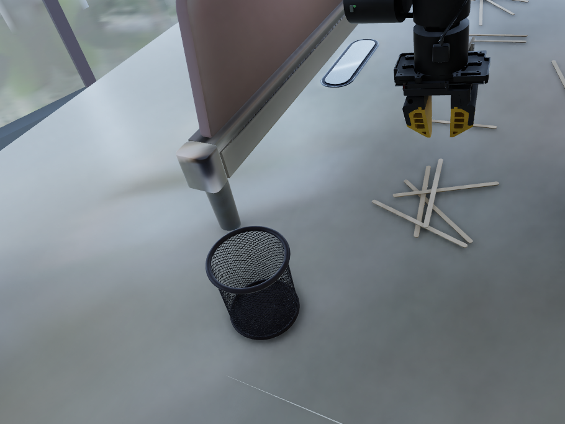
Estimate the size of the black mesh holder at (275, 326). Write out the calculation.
True span ≈ 12.8 cm
Edges: (233, 230), (284, 332)
Span in the image = √((284 − 233)² + (332 − 230)²) = 114 px
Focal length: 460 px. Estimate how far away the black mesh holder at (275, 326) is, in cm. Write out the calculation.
Distance from the camera = focal length × true span / span in the image = 460 × 12.8 / 114 = 51.6 cm
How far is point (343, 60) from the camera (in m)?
0.98
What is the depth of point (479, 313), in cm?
48.7
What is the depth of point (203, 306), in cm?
57.2
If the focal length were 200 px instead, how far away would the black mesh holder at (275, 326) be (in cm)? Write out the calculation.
Distance from the camera = focal length × true span / span in the image = 200 × 12.8 / 114 = 22.5 cm
